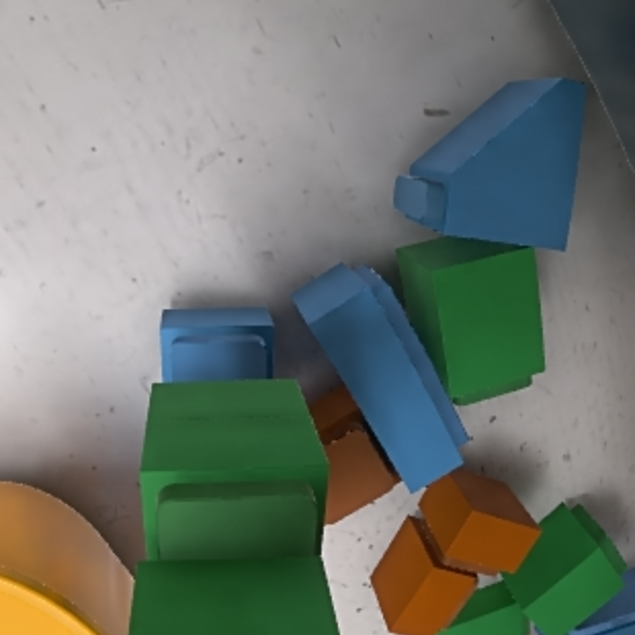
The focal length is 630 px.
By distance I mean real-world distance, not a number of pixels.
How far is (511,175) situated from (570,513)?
14.1 cm

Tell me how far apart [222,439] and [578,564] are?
0.551ft

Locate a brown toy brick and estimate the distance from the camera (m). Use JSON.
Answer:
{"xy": [492, 521], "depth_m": 0.194}

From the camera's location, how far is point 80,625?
0.451ft

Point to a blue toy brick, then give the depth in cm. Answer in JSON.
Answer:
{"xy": [361, 339], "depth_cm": 16.7}

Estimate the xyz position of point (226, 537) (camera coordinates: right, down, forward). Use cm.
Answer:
(-1.4, 3.6, 9.8)

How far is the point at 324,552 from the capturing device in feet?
0.73

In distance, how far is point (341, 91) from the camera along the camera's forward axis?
17.9 centimetres

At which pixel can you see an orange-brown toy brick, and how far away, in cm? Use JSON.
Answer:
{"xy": [429, 607], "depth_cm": 20.1}

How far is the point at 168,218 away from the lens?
179 millimetres

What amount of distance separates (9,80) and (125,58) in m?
0.03

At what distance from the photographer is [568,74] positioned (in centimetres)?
18.9

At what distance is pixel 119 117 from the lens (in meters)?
0.17

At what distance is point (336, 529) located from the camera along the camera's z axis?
22.2 centimetres

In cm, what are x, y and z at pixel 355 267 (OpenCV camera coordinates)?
(1.2, -1.6, 19.5)

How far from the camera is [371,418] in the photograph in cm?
17.5
